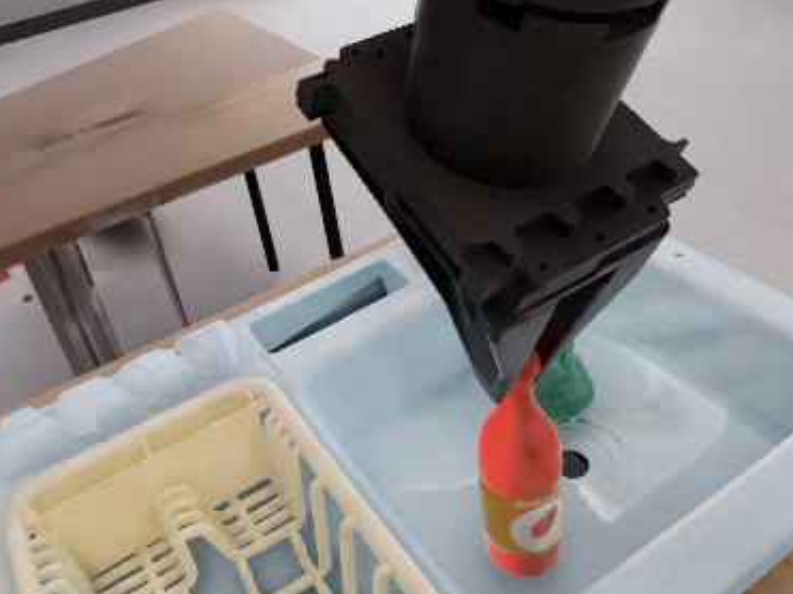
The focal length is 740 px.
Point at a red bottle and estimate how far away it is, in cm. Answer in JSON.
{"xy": [516, 528], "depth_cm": 29.4}
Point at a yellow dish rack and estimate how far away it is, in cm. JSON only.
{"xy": [167, 483], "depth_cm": 34.1}
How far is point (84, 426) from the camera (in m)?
0.360
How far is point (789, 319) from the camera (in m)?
0.357
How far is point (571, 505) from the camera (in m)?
0.354
